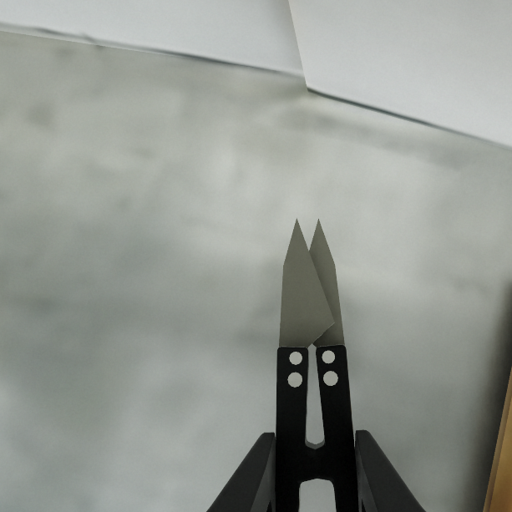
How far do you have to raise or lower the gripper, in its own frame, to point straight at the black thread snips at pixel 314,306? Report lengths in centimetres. Go 3.1 centimetres up.
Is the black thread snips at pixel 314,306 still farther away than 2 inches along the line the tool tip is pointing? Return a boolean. false
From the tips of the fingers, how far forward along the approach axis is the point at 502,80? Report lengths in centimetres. I'd say 7.3 centimetres.
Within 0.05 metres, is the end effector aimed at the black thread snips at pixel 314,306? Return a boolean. true
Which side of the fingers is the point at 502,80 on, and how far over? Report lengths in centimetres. Close to 6.1 centimetres to the right.
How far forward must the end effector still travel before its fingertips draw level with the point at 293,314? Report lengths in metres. It's 0.018 metres.
